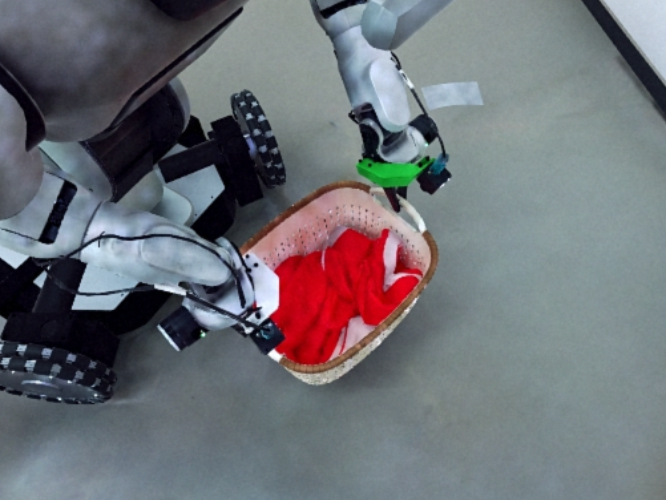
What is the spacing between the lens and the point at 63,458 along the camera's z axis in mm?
816

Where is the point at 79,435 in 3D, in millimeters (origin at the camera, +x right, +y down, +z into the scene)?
(-424, 310, 833)

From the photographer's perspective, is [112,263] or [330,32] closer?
[112,263]

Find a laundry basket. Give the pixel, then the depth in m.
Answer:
(267,234), 0.742 m

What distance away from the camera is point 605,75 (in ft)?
3.976

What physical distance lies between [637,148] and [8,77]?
1.192 meters

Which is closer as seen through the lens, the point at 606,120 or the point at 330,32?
the point at 330,32

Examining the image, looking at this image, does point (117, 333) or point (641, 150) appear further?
point (641, 150)

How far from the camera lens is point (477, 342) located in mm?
875

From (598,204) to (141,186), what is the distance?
0.896 meters

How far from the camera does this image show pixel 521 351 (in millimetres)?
862

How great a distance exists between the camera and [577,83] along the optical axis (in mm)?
1203

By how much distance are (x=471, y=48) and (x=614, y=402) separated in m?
0.931

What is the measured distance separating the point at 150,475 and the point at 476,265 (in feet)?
2.227

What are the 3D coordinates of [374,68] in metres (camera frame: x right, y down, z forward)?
(0.051, -0.225, 0.599)

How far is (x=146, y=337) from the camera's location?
3.010ft

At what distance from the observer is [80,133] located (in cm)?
40.0

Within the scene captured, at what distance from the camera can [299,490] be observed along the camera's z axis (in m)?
0.770
